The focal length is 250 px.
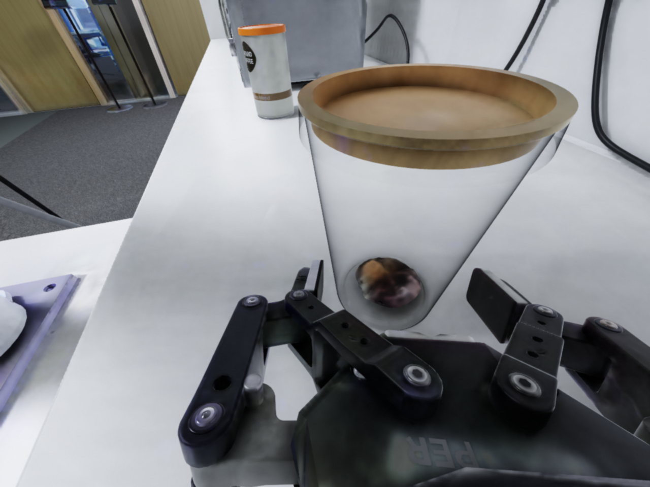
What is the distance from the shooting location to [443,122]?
9.8 cm

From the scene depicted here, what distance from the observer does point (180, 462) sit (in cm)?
12.7

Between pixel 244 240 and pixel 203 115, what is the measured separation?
0.41 metres

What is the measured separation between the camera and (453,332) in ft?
0.55

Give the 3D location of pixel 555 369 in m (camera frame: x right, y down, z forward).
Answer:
(0.062, 0.034, 0.069)

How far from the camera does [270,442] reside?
0.201 feet

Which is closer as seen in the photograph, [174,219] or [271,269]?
[271,269]

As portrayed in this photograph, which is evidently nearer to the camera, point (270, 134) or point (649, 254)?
point (649, 254)

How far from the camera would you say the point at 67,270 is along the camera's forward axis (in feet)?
1.56

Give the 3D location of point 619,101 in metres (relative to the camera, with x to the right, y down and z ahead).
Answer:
(0.353, -0.170, 0.304)

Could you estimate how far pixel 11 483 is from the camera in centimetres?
26.1

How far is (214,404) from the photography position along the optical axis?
0.06 meters

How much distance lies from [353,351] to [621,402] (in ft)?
0.29

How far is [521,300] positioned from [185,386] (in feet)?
0.60

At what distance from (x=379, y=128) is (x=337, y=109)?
5.0 cm

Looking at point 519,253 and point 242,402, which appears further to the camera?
point 519,253

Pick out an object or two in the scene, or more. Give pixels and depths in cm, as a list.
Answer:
- orange lid [259,31]: 38.5 cm
- clear container [379,248]: 10.7 cm
- white canister [267,64]: 41.6 cm

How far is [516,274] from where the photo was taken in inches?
7.84
